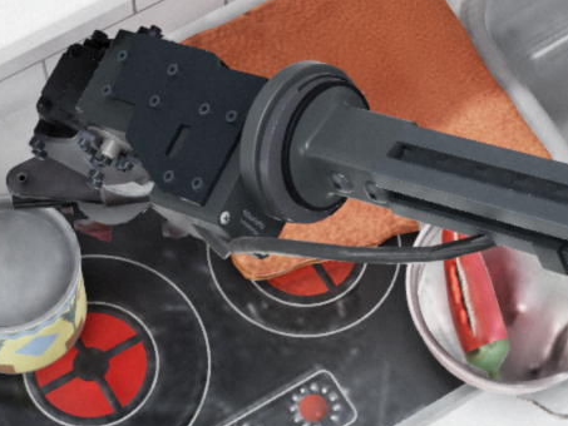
From where the picture was taken, the can at [30, 257] is about 76.9 cm away.
From where the picture was taken, the red chili pepper at [479, 353] is about 78.4 cm away.
From where the picture was taken, the surface at [413, 397] is about 79.8 cm away.
